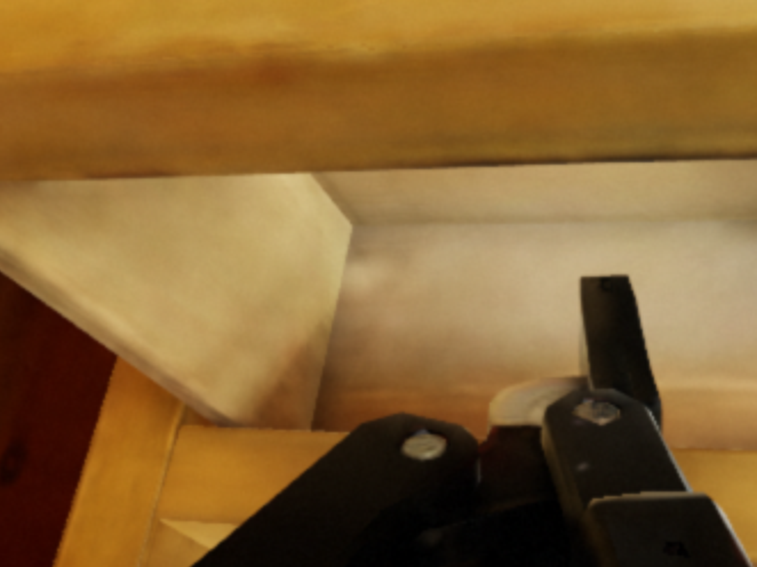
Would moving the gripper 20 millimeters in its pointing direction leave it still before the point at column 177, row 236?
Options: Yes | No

Yes

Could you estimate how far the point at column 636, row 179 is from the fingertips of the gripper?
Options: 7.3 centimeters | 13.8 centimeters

7.3 centimeters

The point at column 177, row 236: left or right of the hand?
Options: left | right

left

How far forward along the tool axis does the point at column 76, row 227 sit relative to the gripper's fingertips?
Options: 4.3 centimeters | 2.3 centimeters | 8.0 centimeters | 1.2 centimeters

1.2 centimeters

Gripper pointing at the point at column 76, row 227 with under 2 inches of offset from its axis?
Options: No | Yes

No

